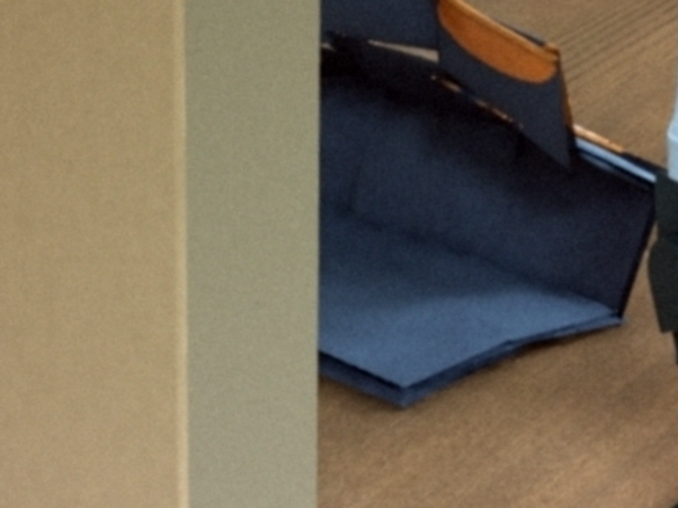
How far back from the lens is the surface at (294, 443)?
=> 1.046 meters
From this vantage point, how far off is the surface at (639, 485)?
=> 1.646 meters
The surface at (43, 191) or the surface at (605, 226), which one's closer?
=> The surface at (43, 191)
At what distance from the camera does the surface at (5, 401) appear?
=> 1.060 meters
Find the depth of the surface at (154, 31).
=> 0.991 meters
